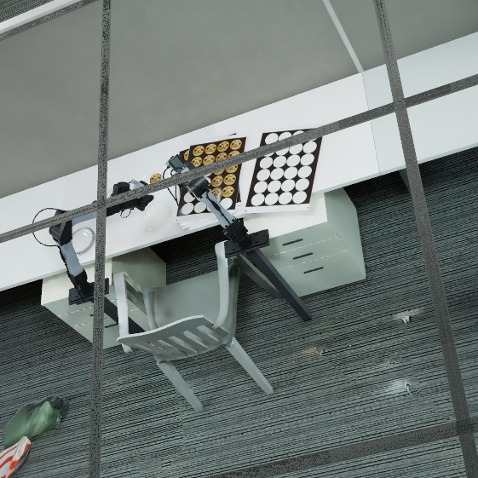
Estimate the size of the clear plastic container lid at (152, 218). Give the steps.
Physical size: about 15.1 cm
Edges: (144, 227), (167, 204)
Apparent size = sqrt((167 - 144)^2 + (227 - 204)^2) = 33 px
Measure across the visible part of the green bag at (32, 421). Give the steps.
Physical size: about 17.3 cm
Edges: (25, 404), (37, 434)
Apparent size = sqrt((37 - 25)^2 + (434 - 404)^2) = 32 px
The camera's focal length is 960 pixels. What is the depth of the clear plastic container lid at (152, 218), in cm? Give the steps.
Distance from the camera = focal length * physical size / apparent size = 960 * 15.1 / 33 = 439.3 cm
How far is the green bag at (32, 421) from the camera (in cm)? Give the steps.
Distance from the camera = focal length * physical size / apparent size = 960 * 17.3 / 32 = 519.0 cm
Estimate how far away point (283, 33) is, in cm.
416.5
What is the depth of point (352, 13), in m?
4.090
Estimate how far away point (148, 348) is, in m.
4.266
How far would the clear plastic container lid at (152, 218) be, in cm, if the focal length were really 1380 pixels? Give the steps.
Distance from the camera = focal length * physical size / apparent size = 1380 * 15.1 / 33 = 631.5 cm
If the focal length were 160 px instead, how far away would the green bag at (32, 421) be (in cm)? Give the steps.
Distance from the camera = focal length * physical size / apparent size = 160 * 17.3 / 32 = 86.5 cm
